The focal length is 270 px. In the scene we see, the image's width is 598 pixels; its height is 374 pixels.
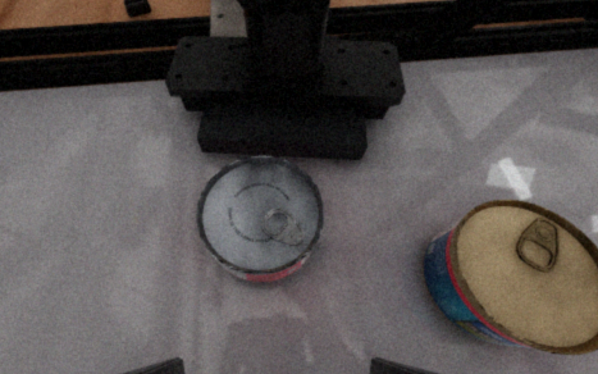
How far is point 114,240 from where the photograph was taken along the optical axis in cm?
18.9

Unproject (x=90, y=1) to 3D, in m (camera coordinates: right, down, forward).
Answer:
(-0.276, -0.242, 0.329)

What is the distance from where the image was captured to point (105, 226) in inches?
7.60

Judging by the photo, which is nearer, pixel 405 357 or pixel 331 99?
pixel 405 357

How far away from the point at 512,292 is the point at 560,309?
0.077 feet

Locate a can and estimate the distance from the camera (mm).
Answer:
(270, 276), 168 mm

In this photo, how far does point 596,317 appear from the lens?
0.514ft

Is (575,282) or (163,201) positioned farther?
(163,201)

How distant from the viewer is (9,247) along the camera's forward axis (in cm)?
17.7

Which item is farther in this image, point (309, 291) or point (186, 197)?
point (186, 197)

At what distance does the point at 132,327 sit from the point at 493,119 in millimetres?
353

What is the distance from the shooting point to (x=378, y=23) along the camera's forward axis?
1.081 ft

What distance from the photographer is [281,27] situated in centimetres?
17.9

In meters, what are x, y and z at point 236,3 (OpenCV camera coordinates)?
(-0.074, -0.206, 0.301)

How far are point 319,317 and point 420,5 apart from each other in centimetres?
35.2

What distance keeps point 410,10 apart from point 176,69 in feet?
0.874

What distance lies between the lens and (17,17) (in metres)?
0.305

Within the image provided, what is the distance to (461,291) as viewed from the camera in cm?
16.0
